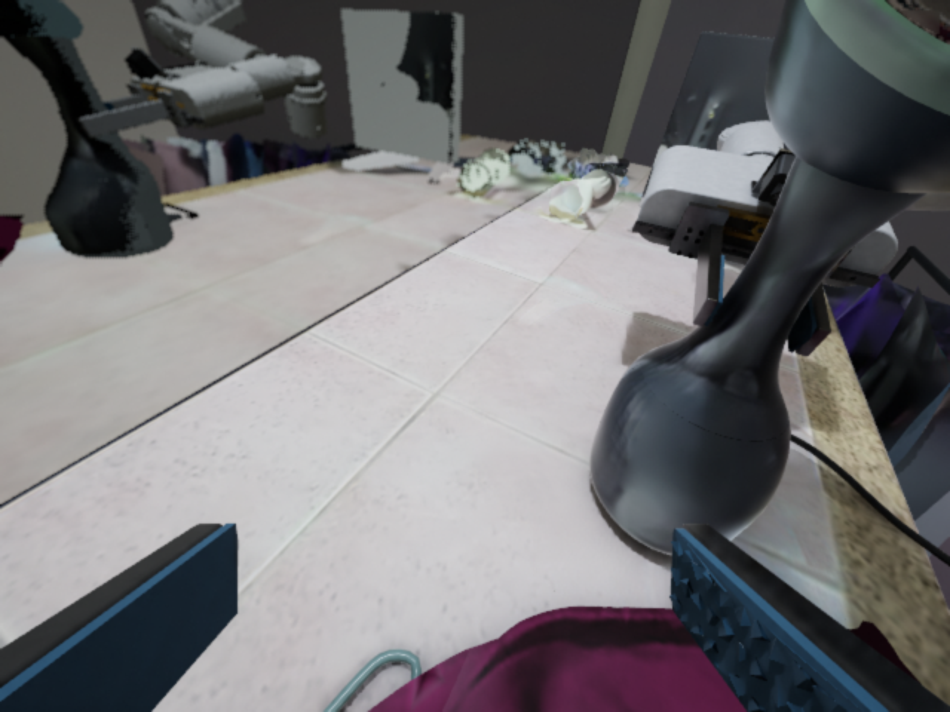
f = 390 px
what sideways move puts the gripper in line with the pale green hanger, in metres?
left: 0.032 m
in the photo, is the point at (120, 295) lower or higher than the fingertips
higher
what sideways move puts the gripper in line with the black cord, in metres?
right: 0.317 m
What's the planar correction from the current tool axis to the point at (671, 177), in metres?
right: 0.152 m / up: 0.173 m
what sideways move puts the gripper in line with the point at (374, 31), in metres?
left: 0.084 m
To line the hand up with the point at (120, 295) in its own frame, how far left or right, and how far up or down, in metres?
left: 0.223 m / up: 0.079 m
